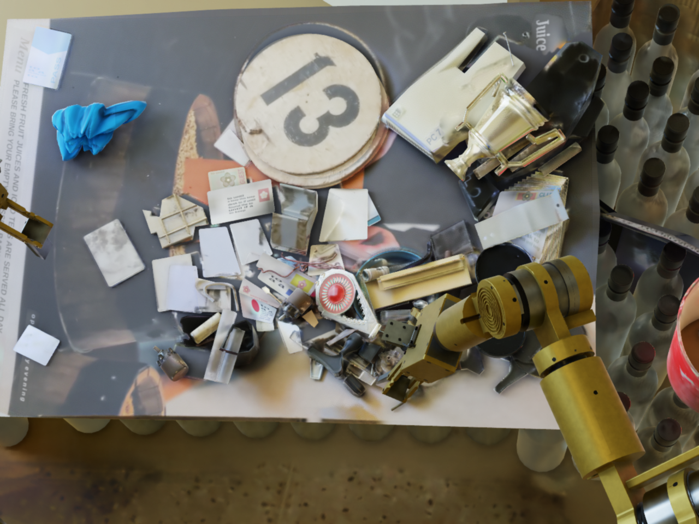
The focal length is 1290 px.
What's the depth to the yellowish rectangular block near [445, 270]? 169 centimetres.
What is the depth value of the surface at [574, 382]? 125 centimetres.
Are the camera and the grey metal strip near [513, 216] separated by more than 300 centimetres? (Y/N) N.
How far off is the blue cloth near [92, 118] from whoever took this picture? 180 centimetres.
Who's farther from the camera here, the gold trophy cup near [509, 104] or the surface at [573, 456]? The gold trophy cup near [509, 104].
What is the distance between the yellowish rectangular block near [445, 270] and the blue cloth near [92, 118], measured point to point? 54 centimetres.
Please give distance of the surface at [409, 314] from the grey metal strip near [513, 216]. 19 centimetres.
Range to the loose card near [205, 306]? 174 centimetres.
